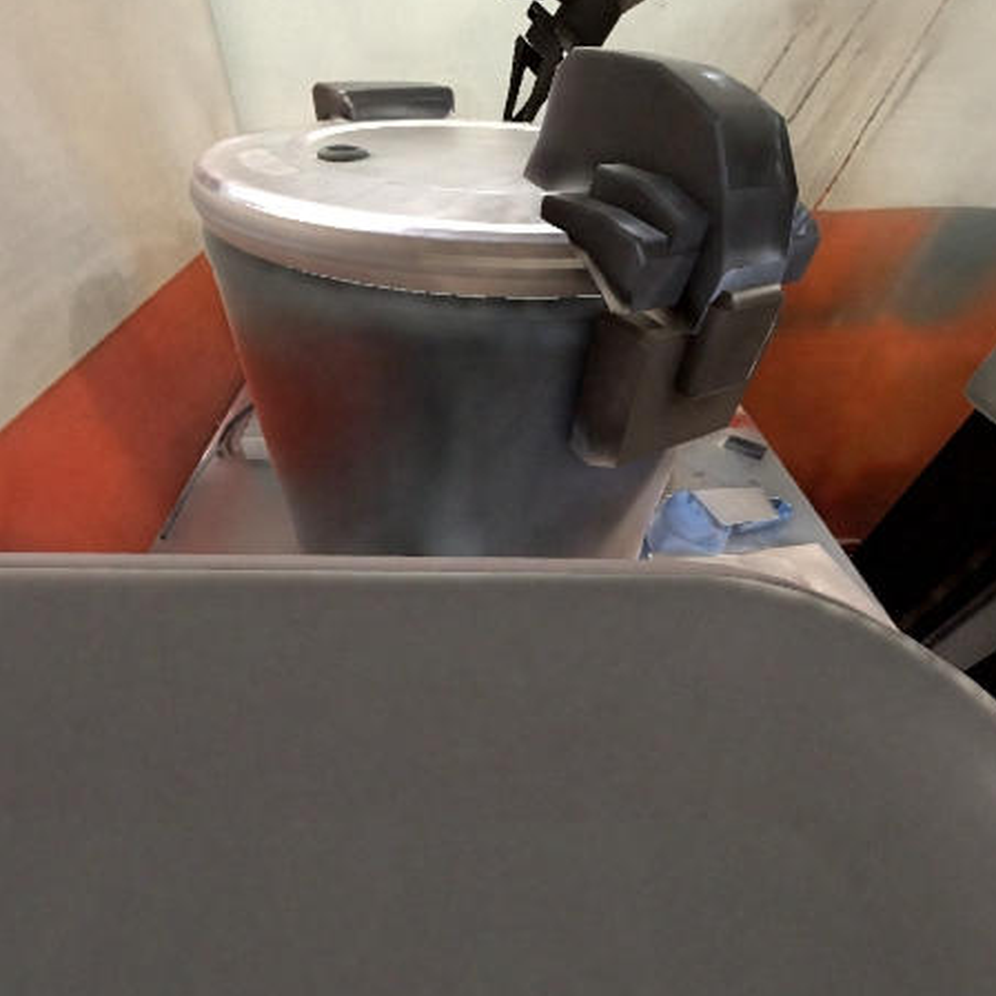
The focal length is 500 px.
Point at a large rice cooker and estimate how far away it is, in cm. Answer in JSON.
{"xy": [484, 302], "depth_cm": 23.4}
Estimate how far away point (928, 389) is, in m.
1.161
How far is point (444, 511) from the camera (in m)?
0.324
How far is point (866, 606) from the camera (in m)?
0.498
